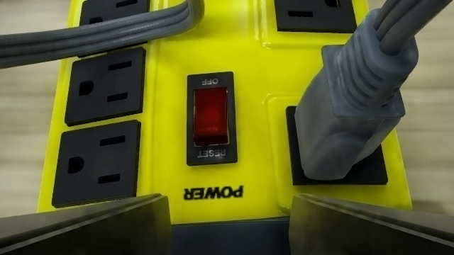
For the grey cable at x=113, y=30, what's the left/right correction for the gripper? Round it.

Left: 4cm.

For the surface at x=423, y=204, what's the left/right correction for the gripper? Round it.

Right: 7cm.

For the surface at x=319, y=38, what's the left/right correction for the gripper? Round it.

Right: 3cm.

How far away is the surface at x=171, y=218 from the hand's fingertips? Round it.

Around 5cm.

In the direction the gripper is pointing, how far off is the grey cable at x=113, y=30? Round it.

Around 8cm.

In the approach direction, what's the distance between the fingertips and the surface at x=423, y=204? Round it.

Around 6cm.

